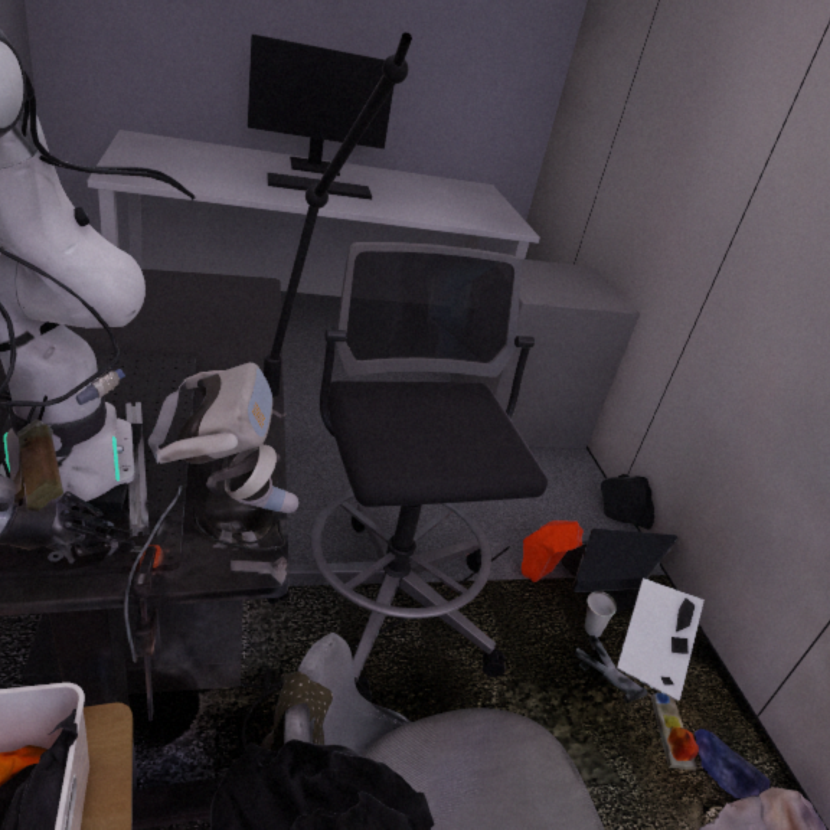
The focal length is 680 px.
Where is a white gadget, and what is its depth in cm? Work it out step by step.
Position in the image: (221, 427)
Opposite edges: (152, 431), (272, 397)
Apparent size = √((272 - 152)² + (431 - 397)²) = 125 px
Real size ≈ 18.6 cm
Depth = focal length × real size / apparent size = 680 × 18.6 / 125 = 101.2 cm
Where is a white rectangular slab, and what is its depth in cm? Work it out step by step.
Position in the image: (665, 607)
Opposite edges: (647, 685), (675, 589)
Apparent size = √((675 - 647)² + (685 - 589)²) = 100 px
Real size ≈ 29.1 cm
Depth = focal length × real size / apparent size = 680 × 29.1 / 100 = 197.9 cm
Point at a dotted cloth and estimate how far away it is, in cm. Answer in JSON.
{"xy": [290, 696], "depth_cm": 87.1}
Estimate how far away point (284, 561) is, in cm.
104.0
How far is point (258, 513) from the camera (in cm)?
111.5
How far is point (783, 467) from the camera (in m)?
1.944
